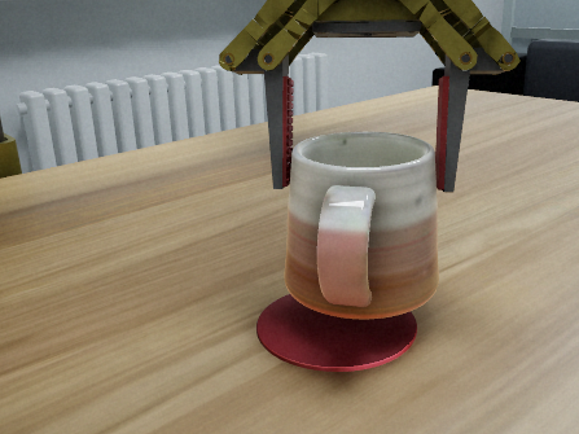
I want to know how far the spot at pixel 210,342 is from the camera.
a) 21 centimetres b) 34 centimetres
b
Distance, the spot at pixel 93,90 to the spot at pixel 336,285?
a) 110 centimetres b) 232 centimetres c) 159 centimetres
c
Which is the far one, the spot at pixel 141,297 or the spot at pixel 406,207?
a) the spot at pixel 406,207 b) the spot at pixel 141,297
b
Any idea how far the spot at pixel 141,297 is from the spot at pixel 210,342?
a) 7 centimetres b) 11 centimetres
a
